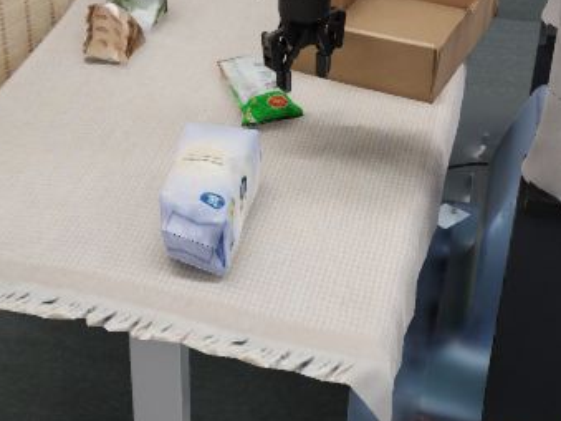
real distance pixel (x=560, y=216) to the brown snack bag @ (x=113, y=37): 0.81 m
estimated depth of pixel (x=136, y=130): 1.80 m
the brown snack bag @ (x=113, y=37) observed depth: 1.99 m
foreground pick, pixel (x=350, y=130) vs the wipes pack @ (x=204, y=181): The wipes pack @ (x=204, y=181)
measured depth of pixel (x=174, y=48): 2.03 m
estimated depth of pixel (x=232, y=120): 1.83 m
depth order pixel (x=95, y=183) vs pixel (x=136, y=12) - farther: Pixel (x=136, y=12)
